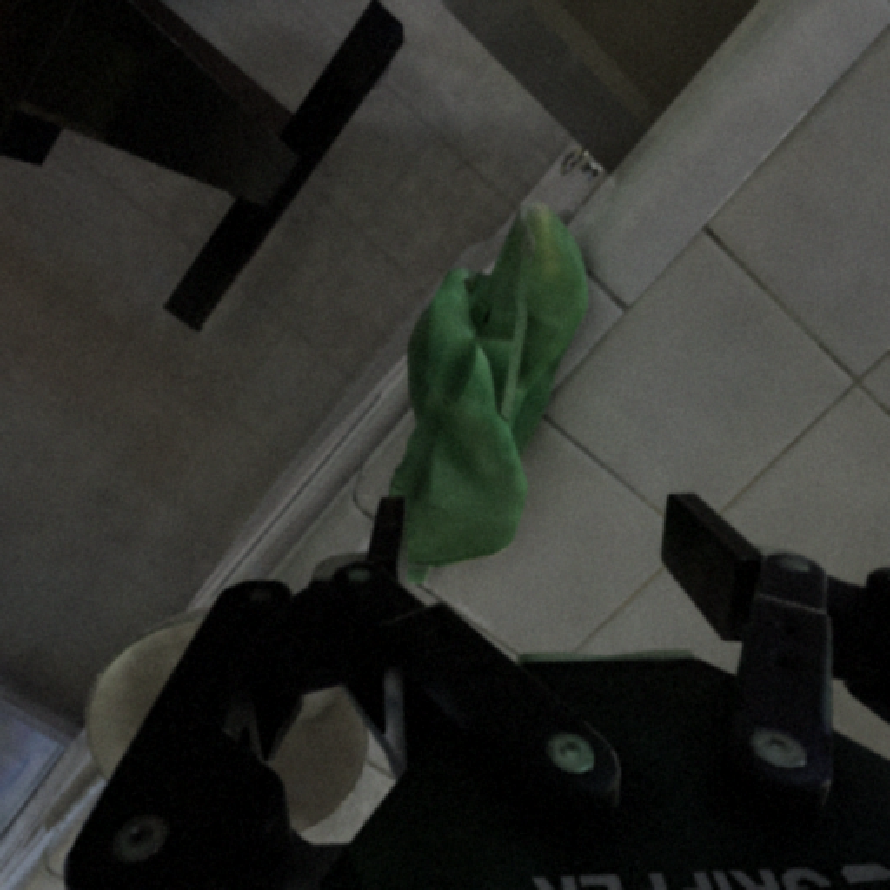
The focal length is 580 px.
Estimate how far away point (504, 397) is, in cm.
23.4
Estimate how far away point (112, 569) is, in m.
1.309
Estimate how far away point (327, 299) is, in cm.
115.1
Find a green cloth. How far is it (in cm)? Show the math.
Position in the image: (499, 395)
Endpoints: (416, 583), (536, 201)
Apparent span = √((536 − 416)² + (583 − 201)²) = 400 px
Actual span ≈ 16.4 cm
Distance from the camera = focal length × actual span ÷ apparent span = 580 × 16.4 ÷ 400 = 23.8 cm
